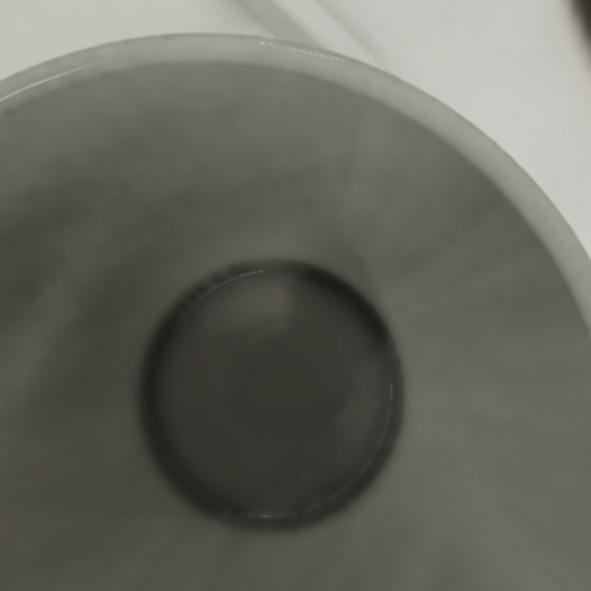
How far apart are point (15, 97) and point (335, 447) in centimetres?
10.8

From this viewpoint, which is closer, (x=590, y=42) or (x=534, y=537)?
(x=534, y=537)

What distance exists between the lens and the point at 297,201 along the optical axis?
8.1 centimetres

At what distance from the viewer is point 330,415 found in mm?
126

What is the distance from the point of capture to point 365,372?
127 millimetres

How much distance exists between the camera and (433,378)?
93 mm

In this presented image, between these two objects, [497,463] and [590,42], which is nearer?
[497,463]

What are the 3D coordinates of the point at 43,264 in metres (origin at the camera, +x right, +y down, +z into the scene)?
(-0.038, -0.005, 0.070)

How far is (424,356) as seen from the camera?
9.7cm

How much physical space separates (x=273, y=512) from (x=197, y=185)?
91mm

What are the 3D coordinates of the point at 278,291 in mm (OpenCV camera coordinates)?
(-5, -1, 132)

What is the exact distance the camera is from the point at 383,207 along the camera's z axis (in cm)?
6.6

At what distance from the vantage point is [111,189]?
67 millimetres

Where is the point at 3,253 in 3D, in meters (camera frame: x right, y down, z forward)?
(-0.039, -0.006, 0.062)

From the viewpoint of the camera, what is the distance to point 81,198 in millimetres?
65

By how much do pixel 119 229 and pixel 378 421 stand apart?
85mm

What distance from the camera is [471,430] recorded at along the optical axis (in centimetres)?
7.2

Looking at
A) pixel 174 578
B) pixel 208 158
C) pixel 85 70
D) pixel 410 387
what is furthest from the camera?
pixel 410 387

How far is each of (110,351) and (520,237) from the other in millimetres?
91

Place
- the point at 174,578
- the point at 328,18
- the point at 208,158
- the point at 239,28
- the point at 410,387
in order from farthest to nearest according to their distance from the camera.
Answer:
the point at 239,28, the point at 328,18, the point at 410,387, the point at 174,578, the point at 208,158

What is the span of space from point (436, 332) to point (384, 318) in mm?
38

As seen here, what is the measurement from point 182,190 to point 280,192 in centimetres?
1.6

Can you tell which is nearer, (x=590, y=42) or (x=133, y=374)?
(x=133, y=374)
